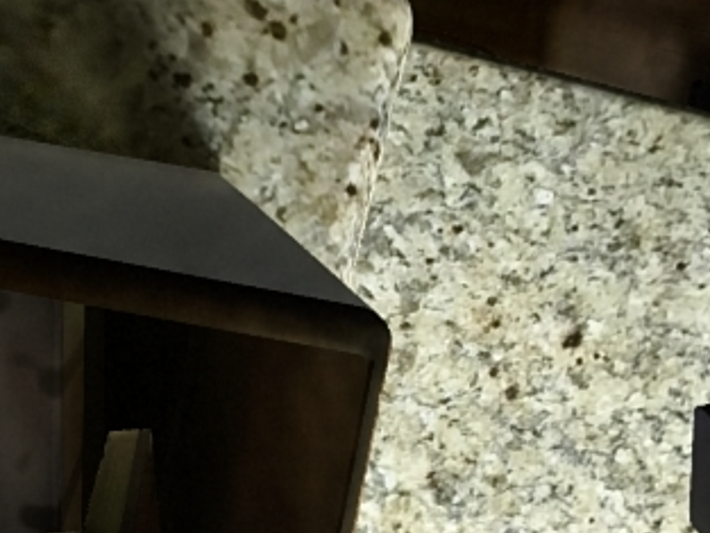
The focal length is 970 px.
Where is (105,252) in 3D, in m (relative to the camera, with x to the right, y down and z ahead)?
(-0.028, -0.002, 0.104)

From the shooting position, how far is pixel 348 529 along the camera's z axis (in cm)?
11.0

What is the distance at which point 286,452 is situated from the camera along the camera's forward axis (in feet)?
0.477

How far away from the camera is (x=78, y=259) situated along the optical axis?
0.100m

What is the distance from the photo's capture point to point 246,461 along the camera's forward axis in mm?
182

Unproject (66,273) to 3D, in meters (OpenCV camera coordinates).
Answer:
(-0.031, 0.001, 0.099)

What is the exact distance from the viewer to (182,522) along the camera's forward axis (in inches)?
10.42

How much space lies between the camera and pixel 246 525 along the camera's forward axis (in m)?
0.170

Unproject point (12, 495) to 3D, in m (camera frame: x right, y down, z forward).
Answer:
(-0.051, 0.034, 0.140)

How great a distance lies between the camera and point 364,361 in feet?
0.361

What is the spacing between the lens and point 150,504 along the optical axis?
0.467 feet

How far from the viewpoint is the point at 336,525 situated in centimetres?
11.0
